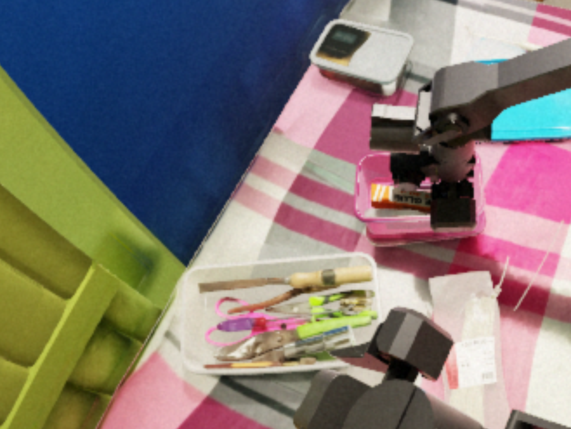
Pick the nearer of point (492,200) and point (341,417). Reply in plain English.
Point (341,417) is nearer.
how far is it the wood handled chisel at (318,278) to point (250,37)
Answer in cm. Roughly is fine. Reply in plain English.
About 38 centimetres, straight-line.
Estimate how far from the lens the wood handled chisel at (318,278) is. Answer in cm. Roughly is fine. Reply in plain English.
Somewhere near 78 centimetres.
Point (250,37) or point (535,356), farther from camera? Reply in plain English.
Point (250,37) is deeper.
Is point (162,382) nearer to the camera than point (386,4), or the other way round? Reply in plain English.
Point (162,382) is nearer.
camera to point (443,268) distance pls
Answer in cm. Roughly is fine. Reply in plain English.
That's 79 centimetres.
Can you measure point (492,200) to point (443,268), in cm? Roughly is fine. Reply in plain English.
Around 13 centimetres, point to point.
